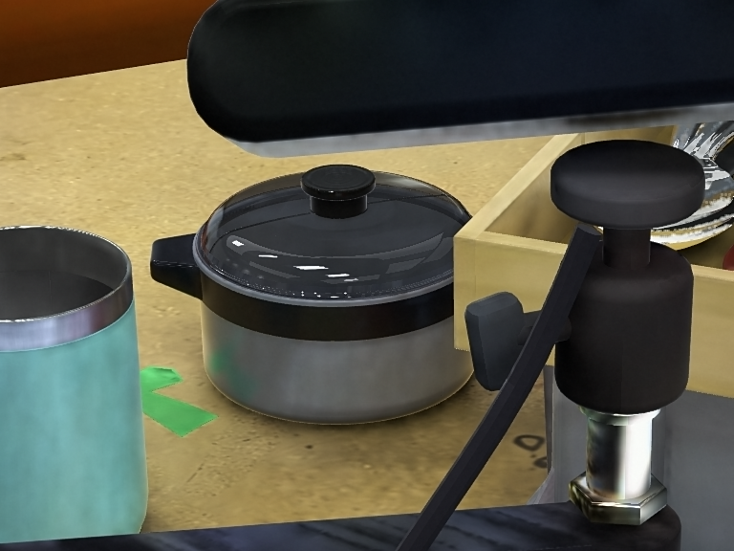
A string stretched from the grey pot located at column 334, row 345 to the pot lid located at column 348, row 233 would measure 0.049 metres.
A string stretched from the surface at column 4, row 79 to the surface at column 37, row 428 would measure 1.738 metres.
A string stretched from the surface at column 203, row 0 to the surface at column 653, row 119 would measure 2.264 metres.
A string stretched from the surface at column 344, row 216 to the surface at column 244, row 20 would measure 0.644 metres.
